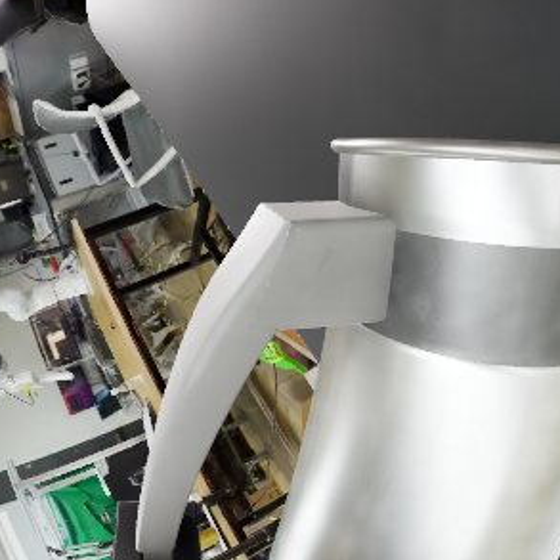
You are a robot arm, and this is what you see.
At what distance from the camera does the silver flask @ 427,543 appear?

It's about 0.086 meters away.

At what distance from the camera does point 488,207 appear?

It's about 0.072 meters away.

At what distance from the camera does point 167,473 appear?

It's about 0.090 meters away.

